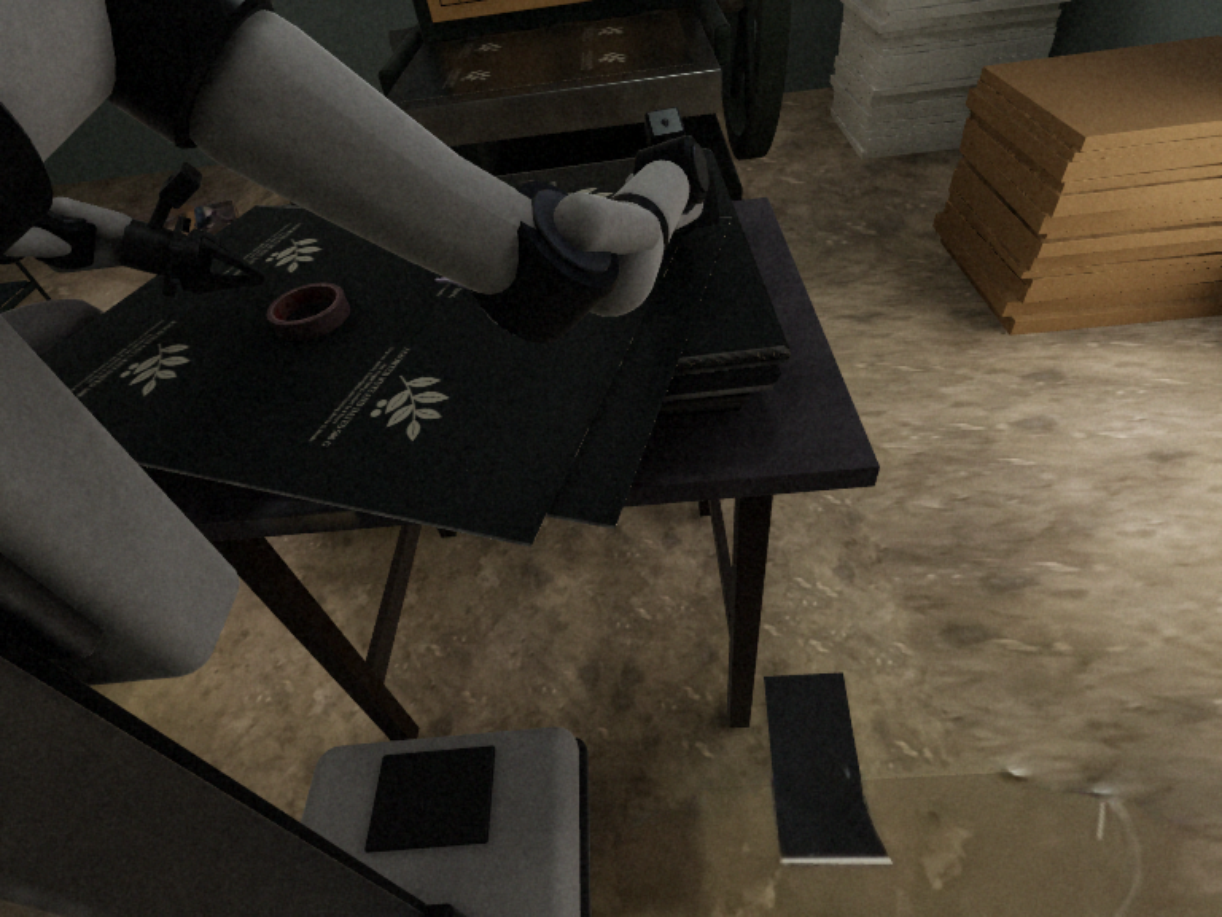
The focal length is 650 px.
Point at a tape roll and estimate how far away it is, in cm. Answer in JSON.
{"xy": [291, 303], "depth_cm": 84.1}
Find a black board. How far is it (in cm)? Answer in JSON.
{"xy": [820, 799], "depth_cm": 118.2}
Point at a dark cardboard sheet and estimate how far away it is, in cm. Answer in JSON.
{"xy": [649, 354], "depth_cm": 70.5}
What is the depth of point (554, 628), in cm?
149.1
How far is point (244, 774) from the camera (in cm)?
133.6
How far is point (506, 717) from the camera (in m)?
1.358
